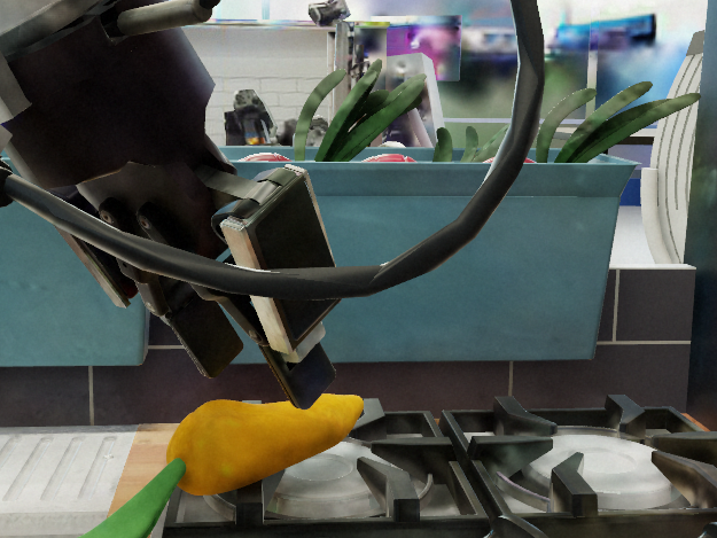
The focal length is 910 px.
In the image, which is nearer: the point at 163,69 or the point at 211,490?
the point at 163,69

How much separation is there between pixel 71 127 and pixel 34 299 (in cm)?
24.7

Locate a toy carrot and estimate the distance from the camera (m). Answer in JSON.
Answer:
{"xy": [212, 461], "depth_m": 0.365}

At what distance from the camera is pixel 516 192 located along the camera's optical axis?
513 mm

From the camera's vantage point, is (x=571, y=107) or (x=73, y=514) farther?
(x=571, y=107)

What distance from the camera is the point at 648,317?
58.2cm

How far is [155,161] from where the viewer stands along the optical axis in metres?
0.29

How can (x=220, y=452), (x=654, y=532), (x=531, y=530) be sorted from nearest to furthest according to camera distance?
(x=531, y=530)
(x=220, y=452)
(x=654, y=532)

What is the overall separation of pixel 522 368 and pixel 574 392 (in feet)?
0.12

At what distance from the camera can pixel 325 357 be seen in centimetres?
36.0

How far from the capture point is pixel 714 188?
0.56m

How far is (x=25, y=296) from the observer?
1.641 ft

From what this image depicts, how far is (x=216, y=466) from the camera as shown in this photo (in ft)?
1.20

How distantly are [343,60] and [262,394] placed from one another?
1573 millimetres

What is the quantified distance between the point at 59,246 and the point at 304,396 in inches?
8.24

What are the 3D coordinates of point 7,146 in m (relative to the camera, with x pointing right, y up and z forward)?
(-0.116, 0.041, 0.297)

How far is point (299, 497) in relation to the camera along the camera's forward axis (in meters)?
0.41

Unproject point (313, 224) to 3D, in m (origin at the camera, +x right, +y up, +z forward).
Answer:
(-0.015, 0.015, 0.302)
